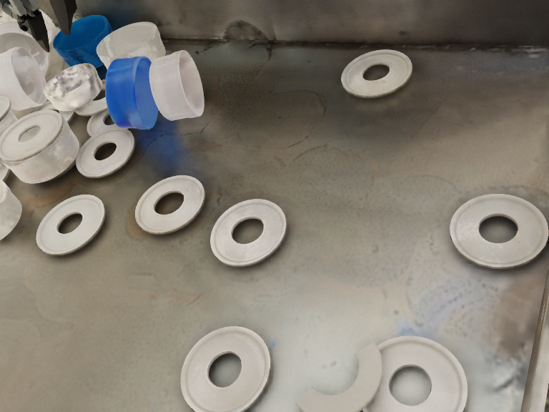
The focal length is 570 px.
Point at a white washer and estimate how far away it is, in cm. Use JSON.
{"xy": [49, 227], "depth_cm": 42.4}
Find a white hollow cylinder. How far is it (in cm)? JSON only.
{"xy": [181, 69], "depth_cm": 47.1}
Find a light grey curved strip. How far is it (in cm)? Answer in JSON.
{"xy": [324, 403], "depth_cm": 27.9}
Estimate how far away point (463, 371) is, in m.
0.271
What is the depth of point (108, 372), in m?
0.333
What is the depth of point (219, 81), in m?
0.492
